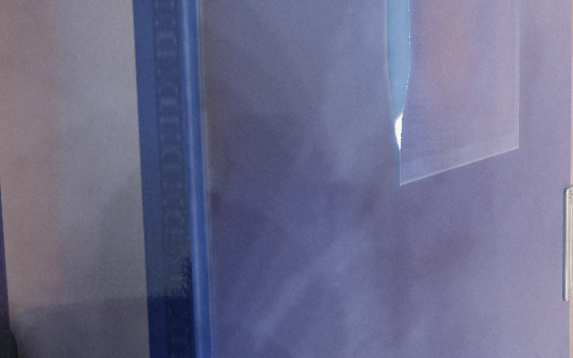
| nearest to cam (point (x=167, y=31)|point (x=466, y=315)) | Point (x=167, y=31). |
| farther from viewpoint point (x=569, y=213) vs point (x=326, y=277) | Point (x=569, y=213). |
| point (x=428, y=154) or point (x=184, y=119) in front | Point (x=184, y=119). |
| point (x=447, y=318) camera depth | 9.3 in. |
